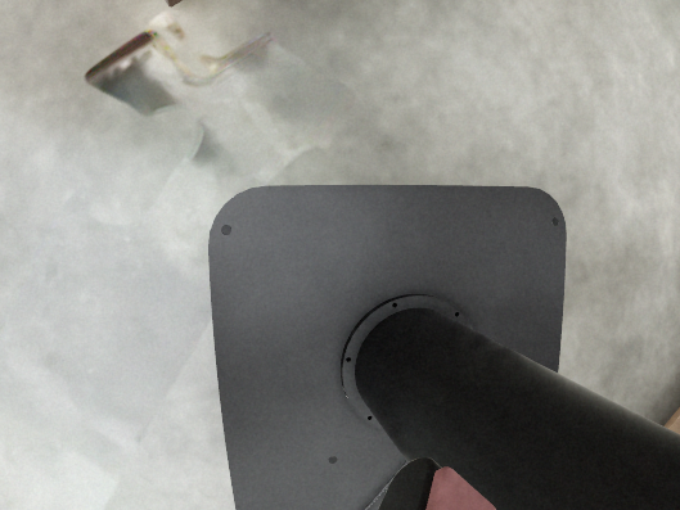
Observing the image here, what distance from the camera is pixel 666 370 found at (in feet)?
4.36

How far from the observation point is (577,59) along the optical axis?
1.12 meters

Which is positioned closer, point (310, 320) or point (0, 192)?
point (310, 320)

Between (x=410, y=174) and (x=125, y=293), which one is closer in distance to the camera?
(x=125, y=293)

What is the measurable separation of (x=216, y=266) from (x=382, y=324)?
0.22 metres

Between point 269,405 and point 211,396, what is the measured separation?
43.6 cm

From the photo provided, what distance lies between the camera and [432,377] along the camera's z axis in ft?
1.48

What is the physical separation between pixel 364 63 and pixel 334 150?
20.6 centimetres

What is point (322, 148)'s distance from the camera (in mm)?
1002

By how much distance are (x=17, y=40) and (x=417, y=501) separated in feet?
3.75

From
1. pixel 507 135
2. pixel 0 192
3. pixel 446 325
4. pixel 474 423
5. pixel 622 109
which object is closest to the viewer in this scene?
pixel 474 423

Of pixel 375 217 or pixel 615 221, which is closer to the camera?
pixel 375 217

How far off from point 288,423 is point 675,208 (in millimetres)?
1329

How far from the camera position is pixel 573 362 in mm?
1221

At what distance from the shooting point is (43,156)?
87.2 centimetres

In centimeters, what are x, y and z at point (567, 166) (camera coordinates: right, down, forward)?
(58.4, -22.8, 114.4)

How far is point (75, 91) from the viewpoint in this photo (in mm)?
871

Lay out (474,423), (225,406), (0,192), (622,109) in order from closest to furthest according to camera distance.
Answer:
(474,423)
(225,406)
(0,192)
(622,109)

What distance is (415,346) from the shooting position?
0.52 metres

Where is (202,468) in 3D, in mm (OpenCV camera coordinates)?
(-323, 489, 1021)

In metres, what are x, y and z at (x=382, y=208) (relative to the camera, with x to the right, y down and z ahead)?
(0.055, -0.061, 0.633)

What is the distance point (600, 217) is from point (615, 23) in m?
0.58

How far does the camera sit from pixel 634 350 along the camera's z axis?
1.28 m
